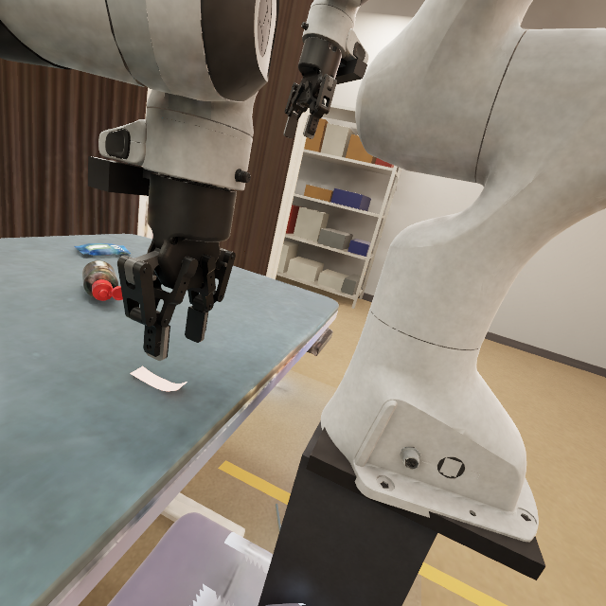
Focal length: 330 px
- Distance (the dark bottle at (x=102, y=286), the blue packet at (x=101, y=251)): 29.6 cm.
- lens-to-blue packet at (x=101, y=251) distance: 76.4 cm.
- the dark bottle at (x=102, y=286) depth estimate: 52.4 cm.
- nearest pick (the white strip at (x=157, y=382), pixel (x=495, y=503)): Pixel (x=495, y=503).
- estimated depth of pixel (x=61, y=81): 97.5 cm.
- pixel (x=342, y=552) camera distance: 34.9 cm.
- closest to lens, pixel (x=138, y=27) or pixel (x=44, y=435): Pixel (x=138, y=27).
